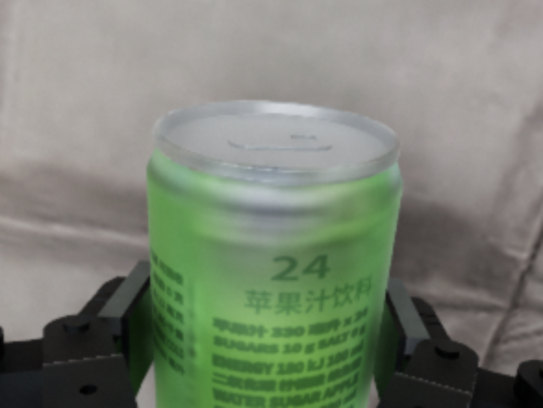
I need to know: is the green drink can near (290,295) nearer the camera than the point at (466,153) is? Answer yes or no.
Yes
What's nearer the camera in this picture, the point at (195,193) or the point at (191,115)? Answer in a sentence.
Of the point at (195,193) and the point at (191,115), the one in front from the camera's view is the point at (195,193).
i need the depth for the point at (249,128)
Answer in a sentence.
The z-distance from the camera to the point at (249,128) is 13.4 centimeters.
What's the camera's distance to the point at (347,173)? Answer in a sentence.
In camera coordinates, the point at (347,173) has a depth of 10.3 centimeters.
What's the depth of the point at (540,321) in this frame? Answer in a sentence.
The range from the camera to the point at (540,321) is 20.7 centimeters.
